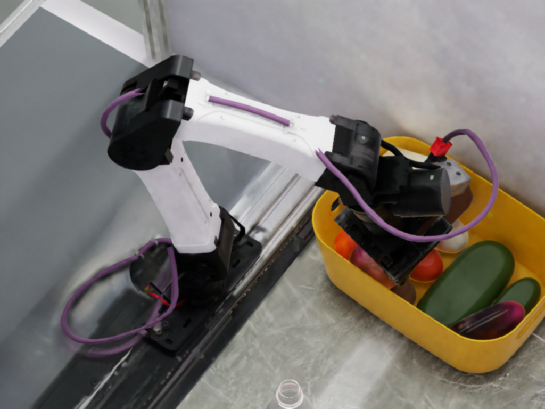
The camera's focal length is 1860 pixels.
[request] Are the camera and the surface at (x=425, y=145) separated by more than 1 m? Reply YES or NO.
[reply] YES
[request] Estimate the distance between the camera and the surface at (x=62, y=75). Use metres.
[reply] 2.68
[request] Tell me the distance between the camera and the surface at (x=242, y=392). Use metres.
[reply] 2.40
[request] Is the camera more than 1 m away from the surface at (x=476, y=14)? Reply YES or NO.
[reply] YES
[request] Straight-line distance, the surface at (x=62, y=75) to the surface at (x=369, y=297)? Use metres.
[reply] 0.59
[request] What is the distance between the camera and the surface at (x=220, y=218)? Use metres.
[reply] 2.35
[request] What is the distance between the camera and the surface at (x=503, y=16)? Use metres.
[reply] 2.15
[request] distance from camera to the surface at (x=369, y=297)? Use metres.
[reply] 2.41
